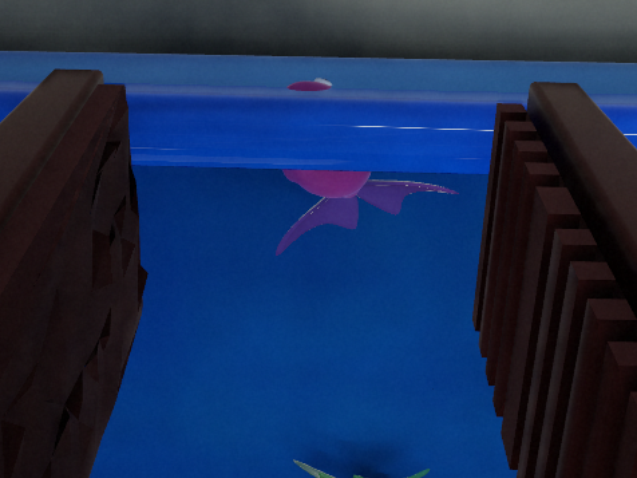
I need to know which is nearer the camera, the pink toy fish near (328, 186) or the point at (256, 176).
[1] the pink toy fish near (328, 186)
[2] the point at (256, 176)
[1]
The point at (272, 22) is it farther from camera than the point at (50, 165)?
[1] Yes
[2] No
[1]
Let me know the depth of the point at (538, 283).
[1] 60 mm
[2] 109 mm
[3] 33 mm
[4] 18 mm
[1]
In this picture, how far from the camera is the point at (133, 71)?
[1] 104 mm
[2] 178 mm
[2]
